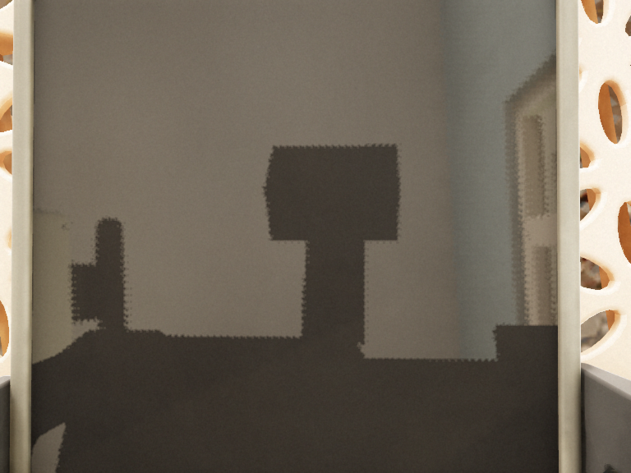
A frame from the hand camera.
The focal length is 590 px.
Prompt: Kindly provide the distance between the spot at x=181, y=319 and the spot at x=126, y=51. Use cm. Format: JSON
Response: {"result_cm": 3.8}

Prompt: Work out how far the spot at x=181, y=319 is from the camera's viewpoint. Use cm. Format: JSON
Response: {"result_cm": 8.1}

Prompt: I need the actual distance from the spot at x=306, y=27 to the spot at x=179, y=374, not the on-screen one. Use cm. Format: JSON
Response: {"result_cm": 5.0}

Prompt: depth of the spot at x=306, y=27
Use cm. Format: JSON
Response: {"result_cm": 8.1}

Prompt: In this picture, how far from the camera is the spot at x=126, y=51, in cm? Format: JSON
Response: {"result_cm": 8.2}

